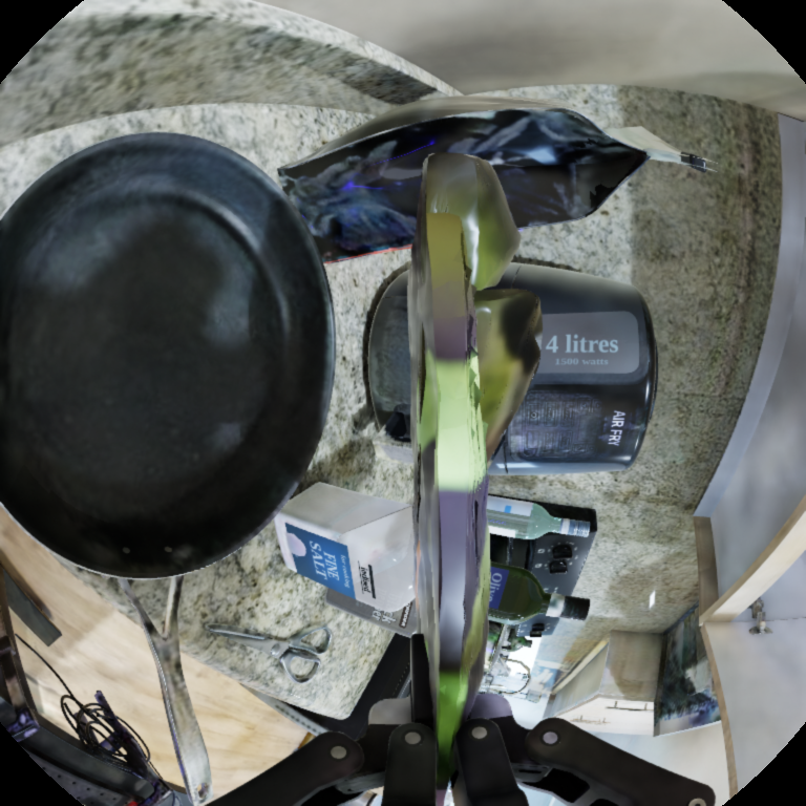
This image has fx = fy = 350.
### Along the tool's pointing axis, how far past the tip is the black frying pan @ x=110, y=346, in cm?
7.4 centimeters

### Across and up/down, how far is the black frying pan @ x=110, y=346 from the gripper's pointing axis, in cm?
18.7 centimeters left, 11.3 centimeters up

